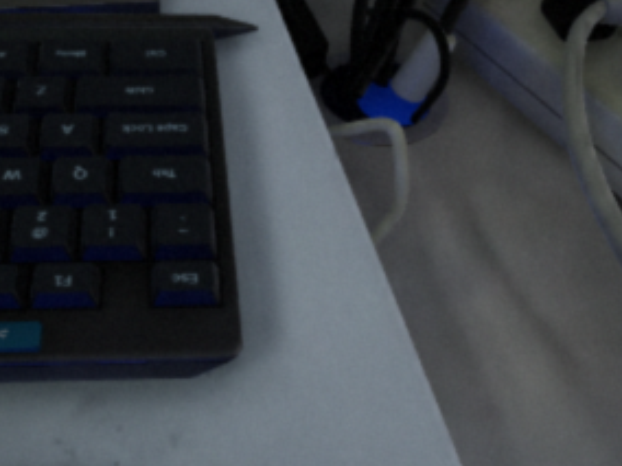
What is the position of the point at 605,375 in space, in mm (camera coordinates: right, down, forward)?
(106, 53, 280)

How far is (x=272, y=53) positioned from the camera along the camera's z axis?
28.5 cm

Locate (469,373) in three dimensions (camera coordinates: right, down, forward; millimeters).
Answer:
(57, 52, 273)

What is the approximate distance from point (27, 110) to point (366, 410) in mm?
136

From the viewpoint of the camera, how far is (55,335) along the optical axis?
17.0cm

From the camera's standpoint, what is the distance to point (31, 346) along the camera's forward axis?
165 millimetres

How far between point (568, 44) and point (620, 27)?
0.223 ft

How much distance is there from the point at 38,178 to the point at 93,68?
0.177 feet

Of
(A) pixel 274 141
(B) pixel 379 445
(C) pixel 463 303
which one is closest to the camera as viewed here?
(B) pixel 379 445

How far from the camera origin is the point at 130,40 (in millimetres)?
251

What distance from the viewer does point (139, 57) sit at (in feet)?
0.803

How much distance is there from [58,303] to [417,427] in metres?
0.098

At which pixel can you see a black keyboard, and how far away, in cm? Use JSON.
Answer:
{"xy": [73, 235], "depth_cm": 19.0}

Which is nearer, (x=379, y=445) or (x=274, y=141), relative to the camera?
(x=379, y=445)

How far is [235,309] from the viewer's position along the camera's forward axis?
0.603 feet

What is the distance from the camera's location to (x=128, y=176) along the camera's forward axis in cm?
20.4

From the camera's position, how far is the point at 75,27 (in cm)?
27.0
